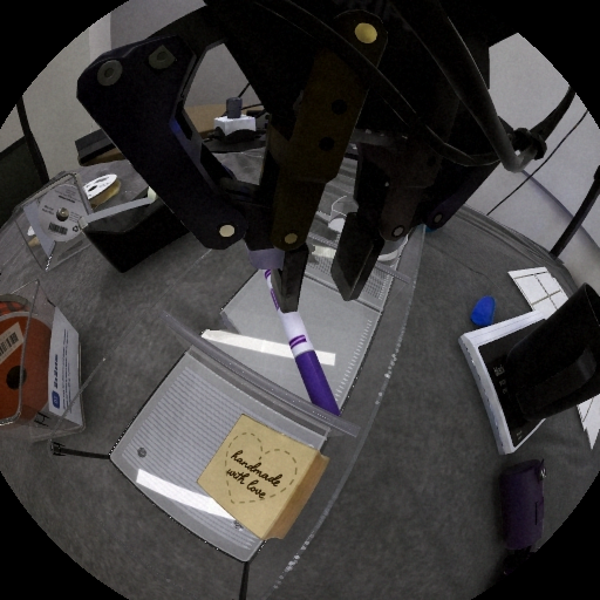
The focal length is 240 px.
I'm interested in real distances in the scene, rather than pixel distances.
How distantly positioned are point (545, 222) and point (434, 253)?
0.678 meters

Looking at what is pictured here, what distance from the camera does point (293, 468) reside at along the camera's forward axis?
0.284ft

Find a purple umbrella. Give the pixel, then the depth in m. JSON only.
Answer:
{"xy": [502, 477], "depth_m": 0.099}

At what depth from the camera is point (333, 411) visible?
12.9cm

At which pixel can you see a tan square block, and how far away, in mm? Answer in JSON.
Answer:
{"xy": [247, 474], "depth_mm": 90}

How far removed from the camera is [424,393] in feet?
0.515

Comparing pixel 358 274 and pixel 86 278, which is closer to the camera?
pixel 358 274

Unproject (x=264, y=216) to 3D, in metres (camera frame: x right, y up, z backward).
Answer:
(-0.010, 0.024, -0.064)

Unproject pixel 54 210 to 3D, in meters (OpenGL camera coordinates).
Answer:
(-0.325, 0.119, -0.177)

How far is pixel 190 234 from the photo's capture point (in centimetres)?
23.4

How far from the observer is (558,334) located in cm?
9.5

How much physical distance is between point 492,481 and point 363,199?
23.4cm

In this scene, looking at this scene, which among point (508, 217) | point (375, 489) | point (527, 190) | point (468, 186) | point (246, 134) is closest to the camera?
point (468, 186)

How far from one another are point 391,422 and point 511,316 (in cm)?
22.6

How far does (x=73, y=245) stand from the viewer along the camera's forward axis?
207 mm

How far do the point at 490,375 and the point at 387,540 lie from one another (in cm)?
15.3

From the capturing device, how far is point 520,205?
55.6 centimetres

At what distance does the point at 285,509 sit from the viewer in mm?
73

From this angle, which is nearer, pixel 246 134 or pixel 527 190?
pixel 246 134
